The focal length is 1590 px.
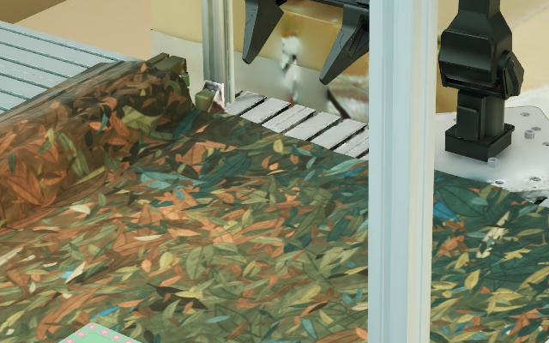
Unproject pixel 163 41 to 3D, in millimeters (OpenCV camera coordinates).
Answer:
(-187, -218, 2679)

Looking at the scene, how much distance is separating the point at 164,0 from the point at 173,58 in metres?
0.58

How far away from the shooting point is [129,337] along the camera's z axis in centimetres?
160.1

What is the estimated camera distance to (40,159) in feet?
6.10

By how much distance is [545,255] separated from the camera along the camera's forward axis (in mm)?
1746

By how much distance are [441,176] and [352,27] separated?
45.4cm

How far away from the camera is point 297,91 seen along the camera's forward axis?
2537 mm

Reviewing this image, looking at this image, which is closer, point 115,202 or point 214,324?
point 214,324

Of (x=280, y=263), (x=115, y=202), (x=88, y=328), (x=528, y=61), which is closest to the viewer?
(x=88, y=328)

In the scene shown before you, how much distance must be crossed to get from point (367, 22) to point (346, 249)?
0.37 meters

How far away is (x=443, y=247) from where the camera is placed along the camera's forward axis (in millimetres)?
1765

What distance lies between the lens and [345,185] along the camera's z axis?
1900 millimetres

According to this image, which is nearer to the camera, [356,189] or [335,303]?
[335,303]

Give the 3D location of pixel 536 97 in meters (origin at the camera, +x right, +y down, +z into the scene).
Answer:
(0.415, -0.118, 2.523)

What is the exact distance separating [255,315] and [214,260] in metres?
0.12

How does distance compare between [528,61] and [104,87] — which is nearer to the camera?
[104,87]

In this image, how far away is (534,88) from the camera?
2.52 meters

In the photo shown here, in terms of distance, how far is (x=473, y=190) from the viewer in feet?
6.07

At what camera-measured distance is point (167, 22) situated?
104.97 inches

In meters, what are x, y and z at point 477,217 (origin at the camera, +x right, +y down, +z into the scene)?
(0.232, 0.052, 1.821)

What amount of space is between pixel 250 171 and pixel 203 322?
345 mm

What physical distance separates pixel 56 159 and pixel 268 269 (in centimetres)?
31.6

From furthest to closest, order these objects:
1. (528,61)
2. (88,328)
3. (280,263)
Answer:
1. (528,61)
2. (280,263)
3. (88,328)
